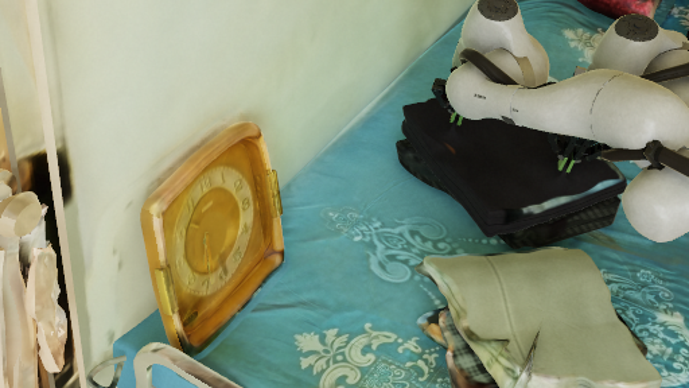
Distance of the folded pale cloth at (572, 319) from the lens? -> 1.67 meters
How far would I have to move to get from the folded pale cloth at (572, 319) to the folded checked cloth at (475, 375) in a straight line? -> 0.19 meters
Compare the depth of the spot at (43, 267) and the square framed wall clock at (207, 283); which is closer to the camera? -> the spot at (43, 267)
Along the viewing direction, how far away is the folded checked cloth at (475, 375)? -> 1.62 meters
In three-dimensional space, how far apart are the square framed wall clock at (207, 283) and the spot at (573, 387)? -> 0.61 meters
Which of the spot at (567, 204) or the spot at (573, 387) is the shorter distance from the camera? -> the spot at (573, 387)
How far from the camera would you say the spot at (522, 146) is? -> 1.99 meters
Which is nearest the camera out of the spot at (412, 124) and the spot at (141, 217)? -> the spot at (141, 217)
